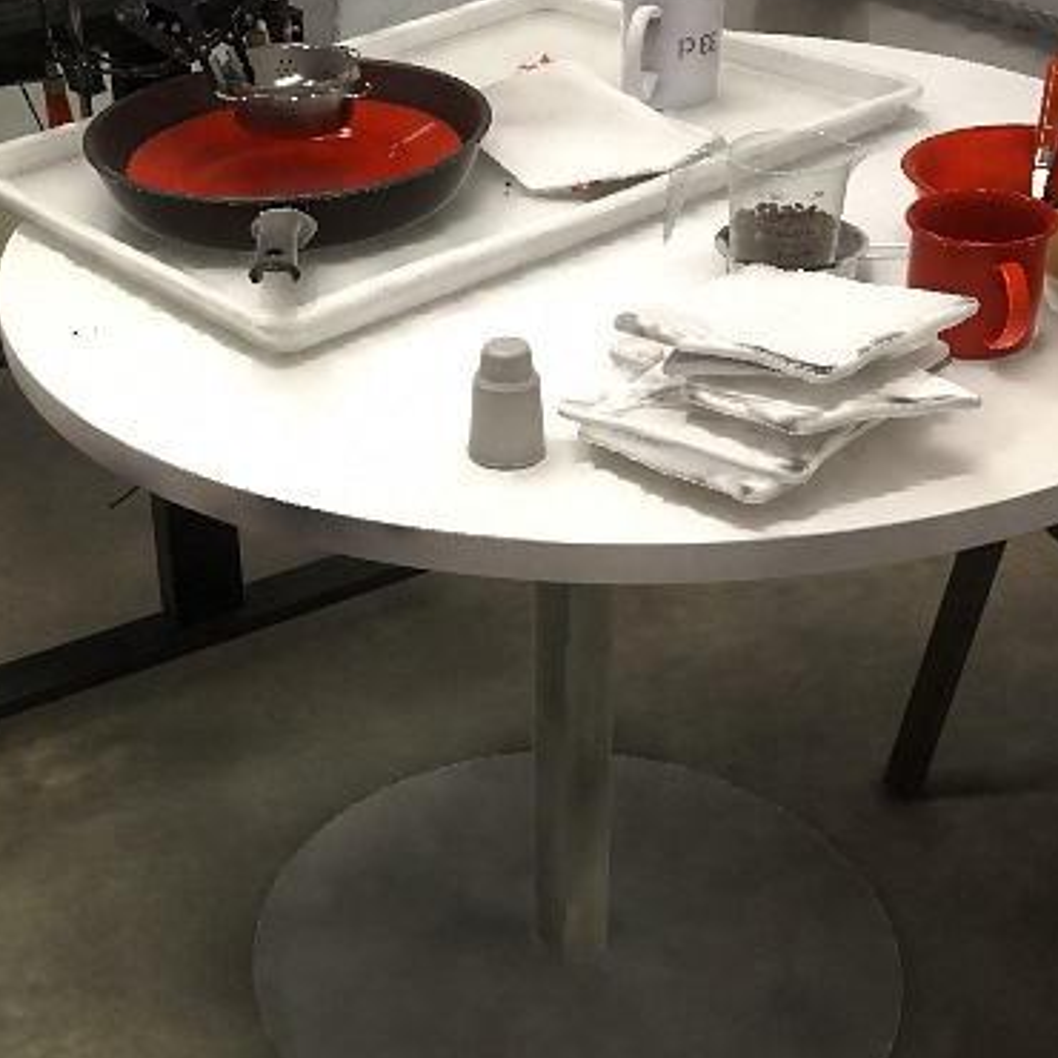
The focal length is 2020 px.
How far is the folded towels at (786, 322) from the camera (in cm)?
114.6
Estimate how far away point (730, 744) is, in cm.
210.5
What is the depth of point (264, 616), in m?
2.284
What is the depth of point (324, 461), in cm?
120.4
